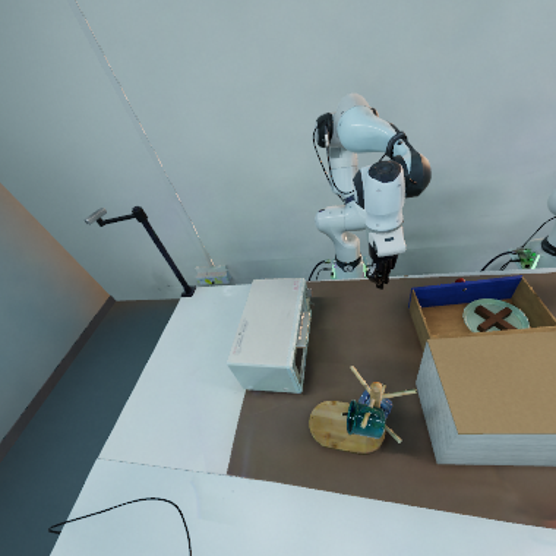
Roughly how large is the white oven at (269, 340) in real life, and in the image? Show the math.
True size ≈ 39.7 cm
Edges: (262, 390), (278, 278)
Apparent size = sqrt((278 - 262)^2 + (390 - 278)^2) = 113 px
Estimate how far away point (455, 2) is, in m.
1.000
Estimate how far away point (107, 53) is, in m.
1.271
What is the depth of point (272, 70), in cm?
122.7
